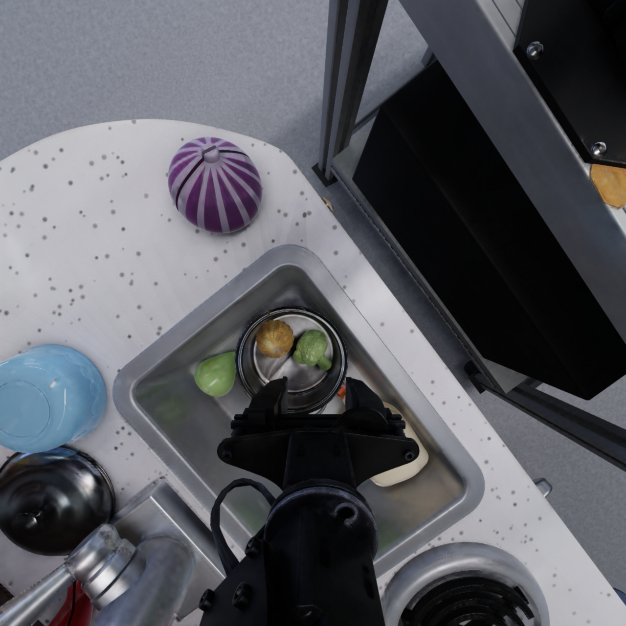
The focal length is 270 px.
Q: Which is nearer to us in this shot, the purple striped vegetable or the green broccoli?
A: The closer one is the purple striped vegetable.
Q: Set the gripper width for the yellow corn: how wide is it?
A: The yellow corn: about 3.7 centimeters.
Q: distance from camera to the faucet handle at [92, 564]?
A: Somewhere near 16.2 centimeters.
